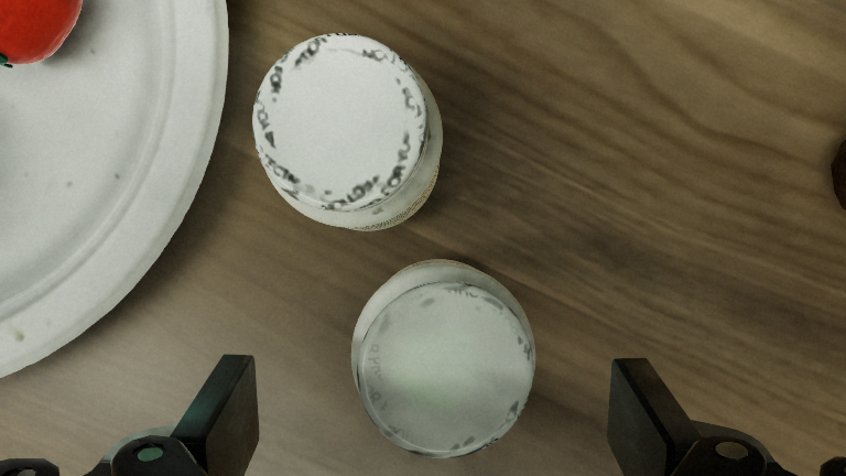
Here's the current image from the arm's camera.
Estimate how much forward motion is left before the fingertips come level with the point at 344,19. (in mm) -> Only counting the approach direction, the point at 344,19 is forward of the fingertip plane by 99 mm.
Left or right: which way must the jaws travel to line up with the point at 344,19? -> The lateral correction needed for the point at 344,19 is to the left.
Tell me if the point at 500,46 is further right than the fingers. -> yes
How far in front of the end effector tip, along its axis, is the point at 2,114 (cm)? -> Looking down the gripper's axis, the fingertips are behind the point at 2,114 by 8.8 cm.
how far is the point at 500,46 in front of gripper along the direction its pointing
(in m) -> Counting only the direction the gripper points, the point at 500,46 is ahead of the jaw tips by 0.096 m.
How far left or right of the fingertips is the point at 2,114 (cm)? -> To line the gripper up with the point at 2,114, it needs to move 14.0 cm left.
